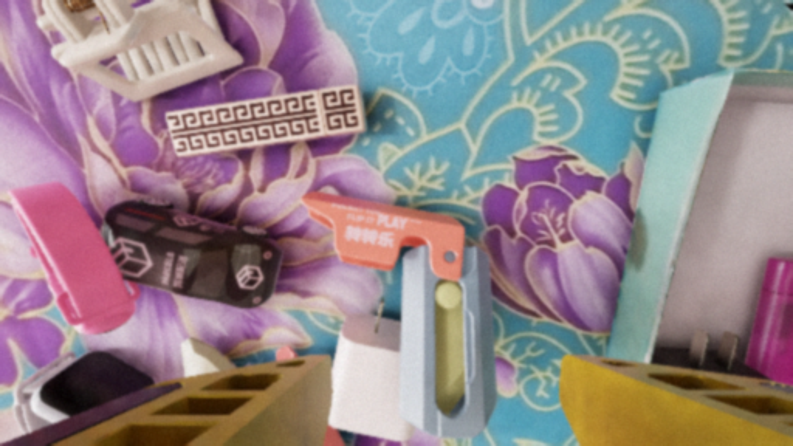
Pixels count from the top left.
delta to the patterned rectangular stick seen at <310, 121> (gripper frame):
Left: 4.8 centimeters; up: 7.3 centimeters; forward: 5.9 centimeters
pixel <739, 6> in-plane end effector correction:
Right: 12.8 centimeters; up: 11.9 centimeters
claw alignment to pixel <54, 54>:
Left: 12.8 centimeters; up: 9.2 centimeters
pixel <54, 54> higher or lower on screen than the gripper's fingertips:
Higher
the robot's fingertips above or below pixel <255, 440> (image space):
Above
